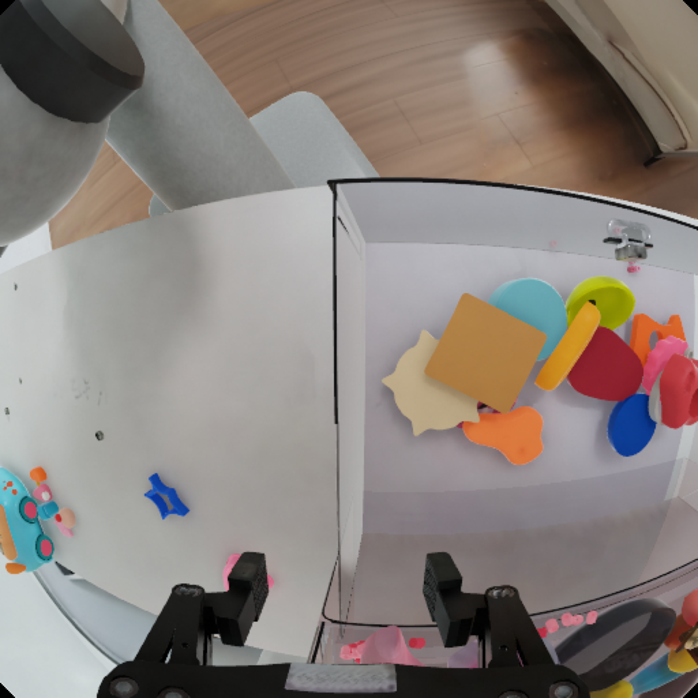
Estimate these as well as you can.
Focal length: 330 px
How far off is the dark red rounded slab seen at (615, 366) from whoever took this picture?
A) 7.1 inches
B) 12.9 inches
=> A
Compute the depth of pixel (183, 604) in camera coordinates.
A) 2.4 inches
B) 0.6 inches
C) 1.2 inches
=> A
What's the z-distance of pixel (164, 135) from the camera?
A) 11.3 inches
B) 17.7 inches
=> A
